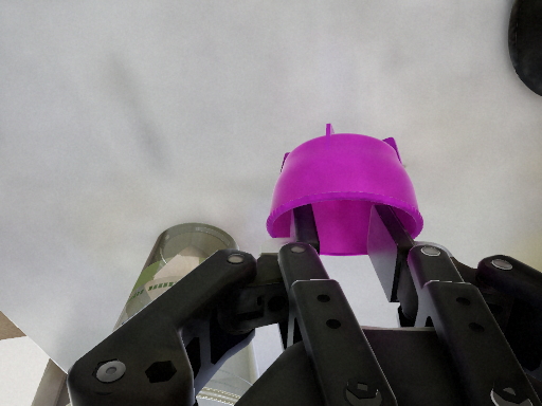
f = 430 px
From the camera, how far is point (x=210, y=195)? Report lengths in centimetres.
Somewhere near 24.0 centimetres.
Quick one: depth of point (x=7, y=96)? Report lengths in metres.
0.198 metres, roughly.
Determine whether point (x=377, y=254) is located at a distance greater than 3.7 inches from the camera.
Yes
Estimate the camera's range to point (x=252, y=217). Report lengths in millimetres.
Roughly 252 millimetres.
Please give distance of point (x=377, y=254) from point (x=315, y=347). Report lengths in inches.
3.2 inches
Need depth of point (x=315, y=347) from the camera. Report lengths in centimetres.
That's 8.3 centimetres.
